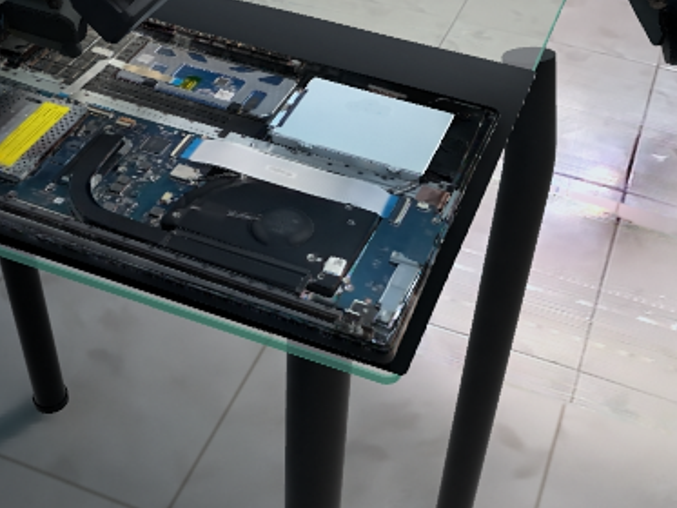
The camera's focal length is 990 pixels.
I need to know which of point column 19, row 403 and the laptop wide ribbon cable at column 356, row 196 is farther from the camera.
=> point column 19, row 403
The silver drive caddy at column 394, row 146: less than 46 in from camera? True or false?
=> true
How far away does the perforated metal shield at column 15, row 142 sit from the point where this was shot?
=> approximately 24.7 in
What's the depth of point column 302, row 263 in this frame?
=> approximately 22.2 in
